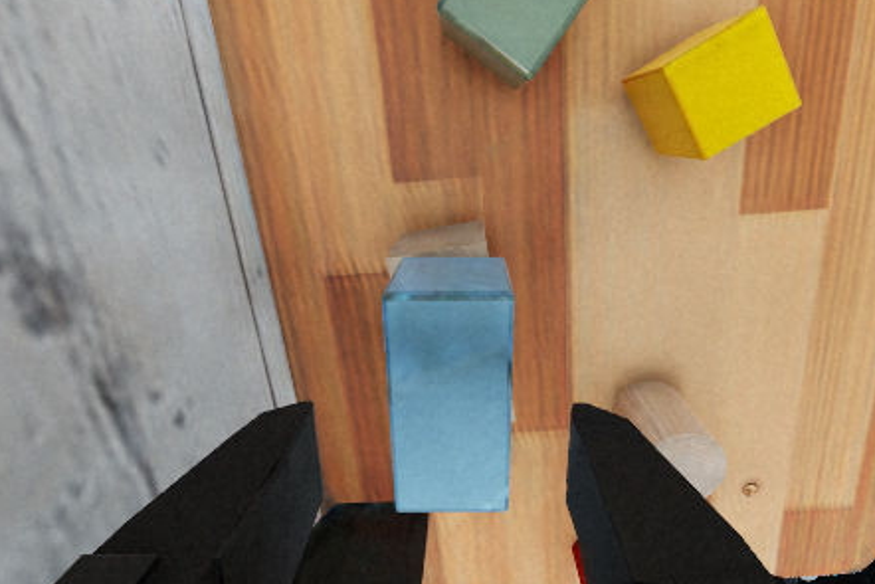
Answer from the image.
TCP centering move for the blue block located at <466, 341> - Right by 0.00 m, up by 0.02 m.
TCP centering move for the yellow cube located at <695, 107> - Right by 0.06 m, up by 0.07 m.
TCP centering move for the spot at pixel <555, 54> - Right by 0.03 m, up by 0.09 m.
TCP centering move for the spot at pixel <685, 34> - Right by 0.07 m, up by 0.10 m.
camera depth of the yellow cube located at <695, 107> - 0.11 m.
